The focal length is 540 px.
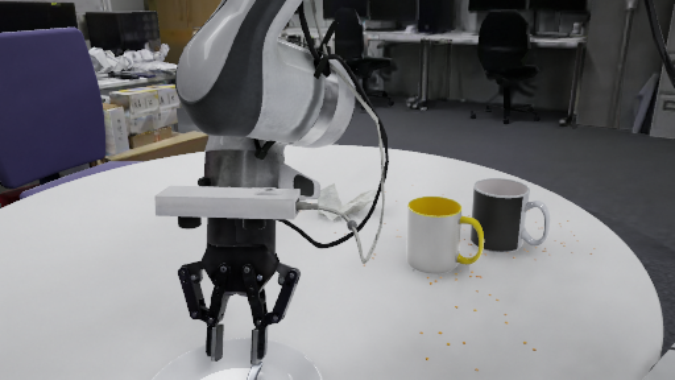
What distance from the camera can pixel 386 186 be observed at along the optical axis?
1182 millimetres

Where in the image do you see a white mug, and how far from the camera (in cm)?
(429, 217), 78.4 cm

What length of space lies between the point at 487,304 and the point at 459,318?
5.7 cm

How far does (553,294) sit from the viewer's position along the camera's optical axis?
0.759 meters

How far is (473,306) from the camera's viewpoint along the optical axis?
73.3 centimetres

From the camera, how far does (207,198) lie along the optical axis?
49.5 cm

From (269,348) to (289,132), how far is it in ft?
0.904

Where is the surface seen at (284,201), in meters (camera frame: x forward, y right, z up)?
(0.488, -0.049, -0.010)

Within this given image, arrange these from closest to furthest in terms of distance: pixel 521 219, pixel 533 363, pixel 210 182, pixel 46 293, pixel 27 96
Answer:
pixel 210 182
pixel 533 363
pixel 46 293
pixel 521 219
pixel 27 96

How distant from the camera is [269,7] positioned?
0.420 m

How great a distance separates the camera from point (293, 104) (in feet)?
1.556

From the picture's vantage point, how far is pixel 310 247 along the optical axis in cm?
90.9

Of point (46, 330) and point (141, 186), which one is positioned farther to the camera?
point (141, 186)

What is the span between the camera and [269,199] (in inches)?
19.26

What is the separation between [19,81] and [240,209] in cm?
160.5

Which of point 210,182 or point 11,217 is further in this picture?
point 11,217

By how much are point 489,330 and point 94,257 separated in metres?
0.632

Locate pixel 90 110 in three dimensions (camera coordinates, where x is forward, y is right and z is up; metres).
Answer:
(1.968, -0.908, 0.293)
